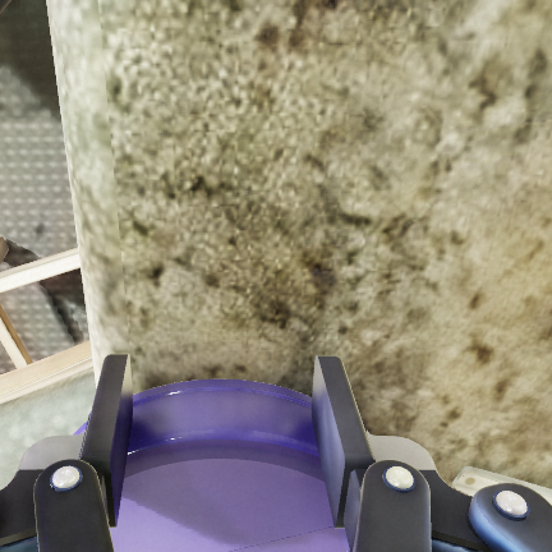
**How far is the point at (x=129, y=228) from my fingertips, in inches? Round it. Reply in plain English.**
Measured at the fingertips, my distance to the point at (x=129, y=228) is 2 inches.

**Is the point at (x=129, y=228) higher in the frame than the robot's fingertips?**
Yes.

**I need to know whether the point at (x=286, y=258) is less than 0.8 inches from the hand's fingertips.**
No.

